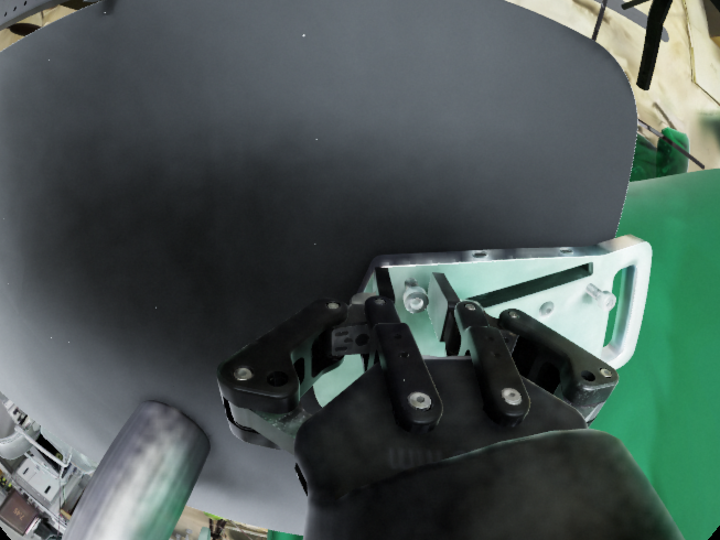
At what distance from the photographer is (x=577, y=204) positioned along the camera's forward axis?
0.580ft

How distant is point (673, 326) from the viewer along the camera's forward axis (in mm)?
261

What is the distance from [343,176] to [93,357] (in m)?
0.333

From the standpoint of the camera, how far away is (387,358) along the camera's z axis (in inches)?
3.36

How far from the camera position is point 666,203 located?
0.396m

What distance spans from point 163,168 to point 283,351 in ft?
0.548

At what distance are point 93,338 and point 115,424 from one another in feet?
0.526

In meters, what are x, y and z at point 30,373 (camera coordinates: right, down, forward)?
(-0.544, 0.183, 0.286)

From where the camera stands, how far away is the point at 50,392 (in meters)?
0.296

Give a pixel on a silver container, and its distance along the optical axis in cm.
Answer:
(152,443), 21.1 cm

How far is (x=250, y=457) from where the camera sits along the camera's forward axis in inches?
11.29

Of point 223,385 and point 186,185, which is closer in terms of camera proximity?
point 223,385

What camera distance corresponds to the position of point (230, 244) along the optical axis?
193 millimetres

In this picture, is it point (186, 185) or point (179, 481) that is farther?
point (179, 481)

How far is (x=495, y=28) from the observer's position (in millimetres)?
136

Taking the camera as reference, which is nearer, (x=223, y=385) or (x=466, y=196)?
(x=223, y=385)

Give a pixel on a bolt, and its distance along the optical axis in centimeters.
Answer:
[415, 304], 16.1 centimeters

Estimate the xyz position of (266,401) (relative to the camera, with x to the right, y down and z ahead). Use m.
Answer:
(-0.024, 0.034, 0.073)

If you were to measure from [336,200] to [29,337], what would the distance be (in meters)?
0.479
